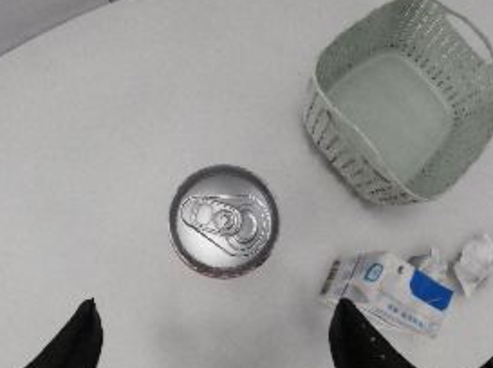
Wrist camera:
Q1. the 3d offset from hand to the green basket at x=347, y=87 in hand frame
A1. Right by 14.1 centimetres, up by 5.9 centimetres, forward by 24.9 centimetres

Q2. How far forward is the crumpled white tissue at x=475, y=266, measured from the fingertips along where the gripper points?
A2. Around 11.5 centimetres

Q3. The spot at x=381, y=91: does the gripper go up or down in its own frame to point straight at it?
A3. Up

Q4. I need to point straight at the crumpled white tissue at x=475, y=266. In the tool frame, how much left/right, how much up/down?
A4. Right by 27.2 centimetres, down by 7.8 centimetres

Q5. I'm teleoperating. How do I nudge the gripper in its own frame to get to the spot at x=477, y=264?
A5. Right by 27.6 centimetres, down by 7.7 centimetres, forward by 11.7 centimetres

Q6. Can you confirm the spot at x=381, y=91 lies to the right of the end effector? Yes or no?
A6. Yes

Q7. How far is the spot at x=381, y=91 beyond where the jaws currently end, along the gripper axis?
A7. Around 25.0 centimetres

